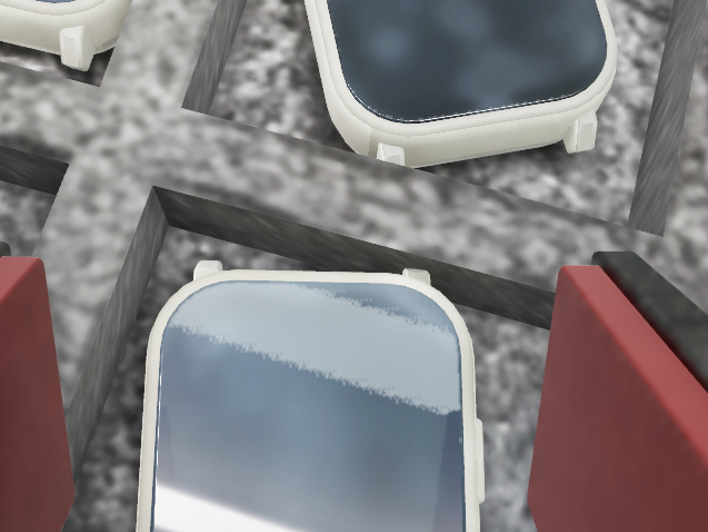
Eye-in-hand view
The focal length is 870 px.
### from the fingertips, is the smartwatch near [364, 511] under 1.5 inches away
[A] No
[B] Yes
[B] Yes

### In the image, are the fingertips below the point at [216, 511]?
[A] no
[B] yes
[A] no

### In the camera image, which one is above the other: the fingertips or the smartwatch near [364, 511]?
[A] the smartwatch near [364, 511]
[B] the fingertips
[B] the fingertips

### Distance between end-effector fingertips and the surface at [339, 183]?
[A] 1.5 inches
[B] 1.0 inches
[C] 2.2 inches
[A] 1.5 inches

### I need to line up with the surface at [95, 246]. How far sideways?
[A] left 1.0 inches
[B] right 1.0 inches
[A] left 1.0 inches

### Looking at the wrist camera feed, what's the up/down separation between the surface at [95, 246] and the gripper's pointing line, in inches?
up 0.1 inches

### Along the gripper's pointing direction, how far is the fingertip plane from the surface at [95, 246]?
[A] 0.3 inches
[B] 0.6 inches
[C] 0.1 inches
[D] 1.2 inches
[D] 1.2 inches

